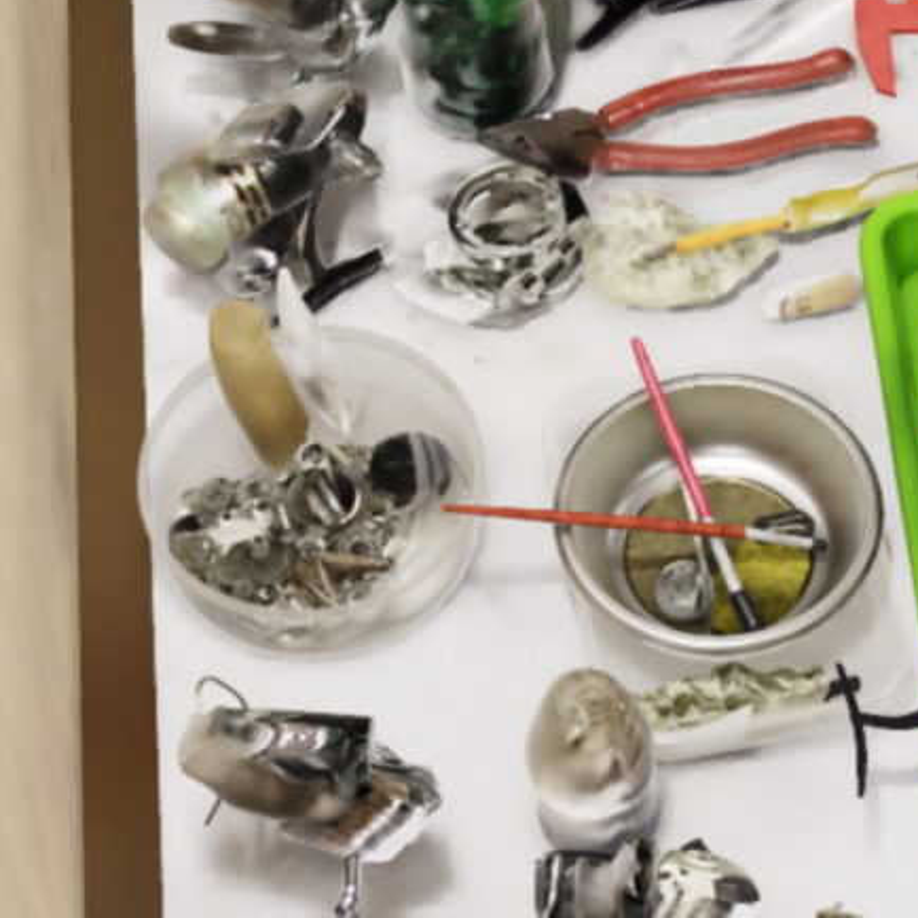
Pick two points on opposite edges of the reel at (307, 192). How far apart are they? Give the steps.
Real span: about 9.7 cm
Endpoints: (190, 270), (371, 150)
Apparent span = sqrt((371 - 190)^2 + (270 - 150)^2) = 217 px
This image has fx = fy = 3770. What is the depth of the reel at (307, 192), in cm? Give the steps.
Distance = focal length * real span / apparent span = 3770 * 9.7 / 217 = 168.5 cm
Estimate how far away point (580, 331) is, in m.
1.72
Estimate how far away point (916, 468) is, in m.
1.62
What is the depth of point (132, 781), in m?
1.60
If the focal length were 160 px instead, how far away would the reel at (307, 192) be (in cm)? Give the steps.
Distance = focal length * real span / apparent span = 160 * 9.7 / 217 = 7.2 cm
